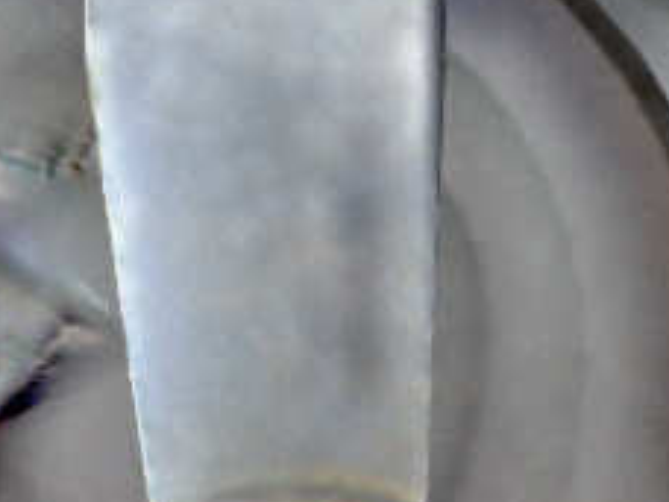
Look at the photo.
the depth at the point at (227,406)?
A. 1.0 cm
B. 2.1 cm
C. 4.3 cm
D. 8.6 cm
D.
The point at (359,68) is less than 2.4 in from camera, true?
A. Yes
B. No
B.
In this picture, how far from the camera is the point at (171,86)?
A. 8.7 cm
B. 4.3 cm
A.
